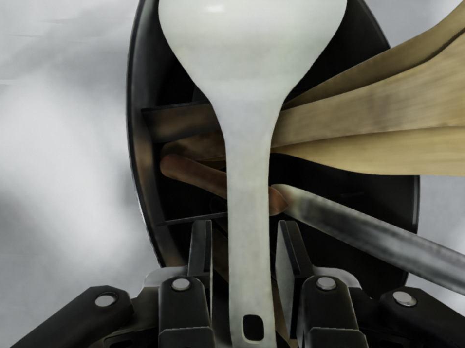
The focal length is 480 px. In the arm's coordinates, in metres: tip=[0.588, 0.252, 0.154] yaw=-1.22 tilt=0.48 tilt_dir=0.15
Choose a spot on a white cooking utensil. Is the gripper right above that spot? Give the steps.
White cooking utensil: at (277, 35)
Spot straight below the gripper: (204, 231)
Error right in the image ≈ 0.024 m
Error up in the image ≈ 0.095 m
Image right, in the arm's axes = (cos(yaw), sin(yaw)) = (cos(-1.22), sin(-1.22)) = (0.344, -0.939)
Image up, in the arm's axes = (-sin(yaw), cos(yaw)) = (0.939, 0.344)
Move = error right × image right + error up × image up = 0.024 × (0.344, -0.939) + 0.095 × (0.939, 0.344) = (0.097, 0.010) m
Target = tip + move = (0.588, 0.252) + (0.097, 0.010) = (0.685, 0.262) m
Length of the move = √(0.097² + 0.010²) = 0.098 m
Lined up (within 0.02 m)? 0.098 ≥ 0.02, so no
